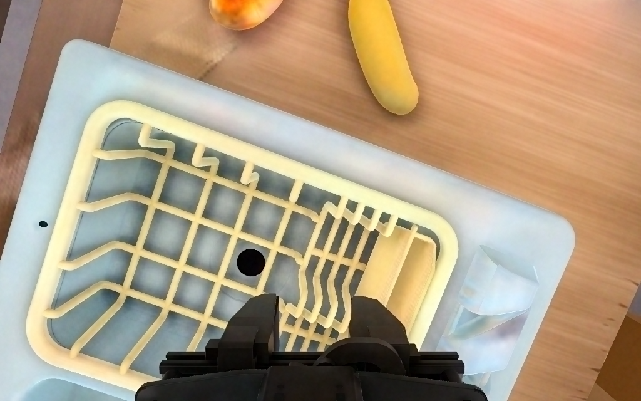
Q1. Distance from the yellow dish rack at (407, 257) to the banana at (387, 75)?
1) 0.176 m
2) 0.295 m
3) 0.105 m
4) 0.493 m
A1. 3

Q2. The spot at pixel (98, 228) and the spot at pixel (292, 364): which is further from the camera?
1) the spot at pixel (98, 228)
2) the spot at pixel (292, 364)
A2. 1

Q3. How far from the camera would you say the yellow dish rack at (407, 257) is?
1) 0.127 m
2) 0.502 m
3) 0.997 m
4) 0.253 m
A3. 4

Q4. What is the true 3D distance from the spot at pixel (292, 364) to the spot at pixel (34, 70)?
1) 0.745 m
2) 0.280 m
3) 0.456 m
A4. 2

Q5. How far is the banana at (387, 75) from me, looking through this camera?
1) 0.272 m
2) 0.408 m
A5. 1

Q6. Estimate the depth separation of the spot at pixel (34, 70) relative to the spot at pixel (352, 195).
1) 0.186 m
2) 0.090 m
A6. 2

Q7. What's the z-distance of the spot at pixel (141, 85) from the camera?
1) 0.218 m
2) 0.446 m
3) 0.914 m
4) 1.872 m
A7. 1

